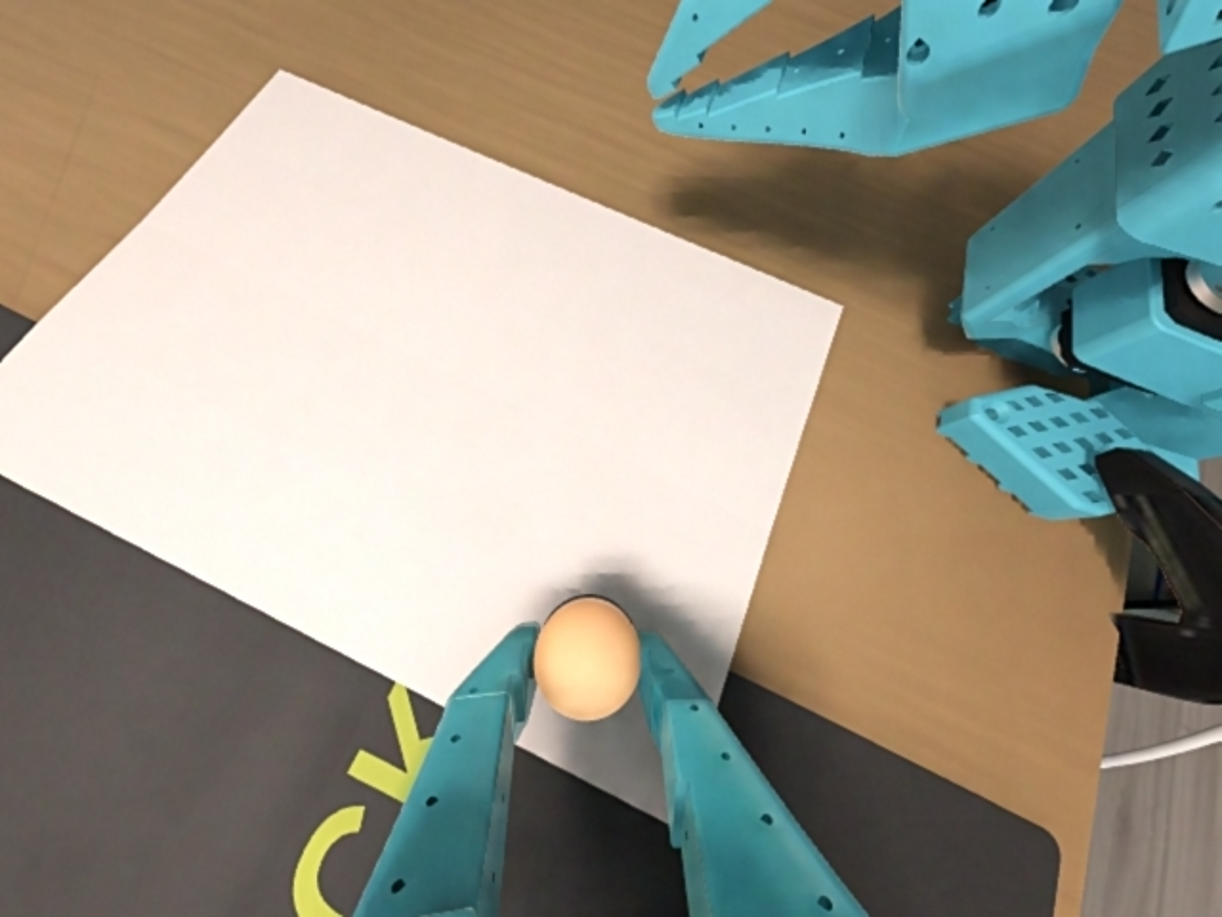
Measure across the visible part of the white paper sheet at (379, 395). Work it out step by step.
Actual size: about 29.6 cm
Opposite edges: (89, 273), (761, 555)
Apparent size = sqrt((761 - 89)^2 + (555 - 273)^2) = 729 px
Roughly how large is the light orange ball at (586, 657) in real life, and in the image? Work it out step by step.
Actual size: about 2.3 cm
Opposite edges: (534, 657), (639, 657)
Apparent size = 639 - 534 = 105 px
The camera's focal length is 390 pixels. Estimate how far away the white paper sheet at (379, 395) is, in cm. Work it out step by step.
Depth = focal length * actual size / apparent size = 390 * 29.6 / 729 = 15.8 cm
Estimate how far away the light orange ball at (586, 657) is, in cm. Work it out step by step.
Depth = focal length * actual size / apparent size = 390 * 2.3 / 105 = 8.5 cm
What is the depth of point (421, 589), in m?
0.139
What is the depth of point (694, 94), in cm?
12.2
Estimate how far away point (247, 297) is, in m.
0.165
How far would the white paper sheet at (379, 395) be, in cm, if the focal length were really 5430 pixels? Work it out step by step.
Depth = focal length * actual size / apparent size = 5430 * 29.6 / 729 = 220.5 cm
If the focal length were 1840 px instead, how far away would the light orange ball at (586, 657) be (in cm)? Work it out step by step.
Depth = focal length * actual size / apparent size = 1840 * 2.3 / 105 = 40.3 cm
